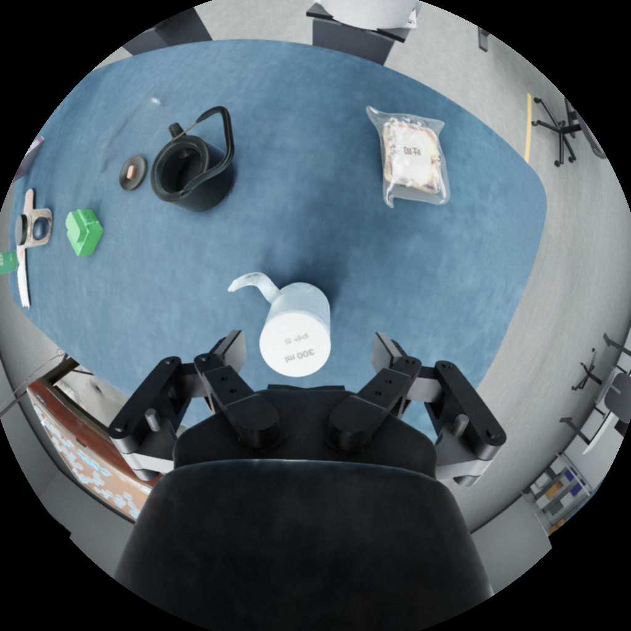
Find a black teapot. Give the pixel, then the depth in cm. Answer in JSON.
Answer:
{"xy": [192, 169], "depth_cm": 22.7}

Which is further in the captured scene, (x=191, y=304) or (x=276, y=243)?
(x=191, y=304)

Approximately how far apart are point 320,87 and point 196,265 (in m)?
0.301

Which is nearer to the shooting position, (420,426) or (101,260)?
(101,260)

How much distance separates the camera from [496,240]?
26.4cm

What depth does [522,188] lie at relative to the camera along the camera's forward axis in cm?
23.2

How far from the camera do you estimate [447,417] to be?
0.078 meters

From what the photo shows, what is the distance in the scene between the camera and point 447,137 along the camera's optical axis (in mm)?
217

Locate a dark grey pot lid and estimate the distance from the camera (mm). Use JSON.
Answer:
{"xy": [129, 172], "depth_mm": 211}

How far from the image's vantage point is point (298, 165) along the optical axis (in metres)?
0.238

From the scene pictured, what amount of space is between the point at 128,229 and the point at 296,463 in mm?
392

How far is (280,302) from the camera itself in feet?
0.738

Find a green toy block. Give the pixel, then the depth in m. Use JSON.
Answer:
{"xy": [85, 230], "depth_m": 0.209}

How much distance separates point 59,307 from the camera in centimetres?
28.4

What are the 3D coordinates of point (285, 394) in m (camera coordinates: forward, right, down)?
(0.082, -0.011, 0.030)

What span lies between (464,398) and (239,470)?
0.280ft

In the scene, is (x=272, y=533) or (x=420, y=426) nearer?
(x=272, y=533)

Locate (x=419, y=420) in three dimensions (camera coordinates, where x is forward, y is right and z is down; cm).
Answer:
(36.7, 19.6, 19.7)

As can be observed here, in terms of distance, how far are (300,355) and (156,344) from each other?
0.270 metres

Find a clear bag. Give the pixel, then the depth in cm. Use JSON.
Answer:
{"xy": [402, 157], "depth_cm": 21.4}

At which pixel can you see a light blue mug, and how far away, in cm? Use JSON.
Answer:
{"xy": [284, 327], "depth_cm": 19.1}

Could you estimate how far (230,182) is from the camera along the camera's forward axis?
0.231 metres
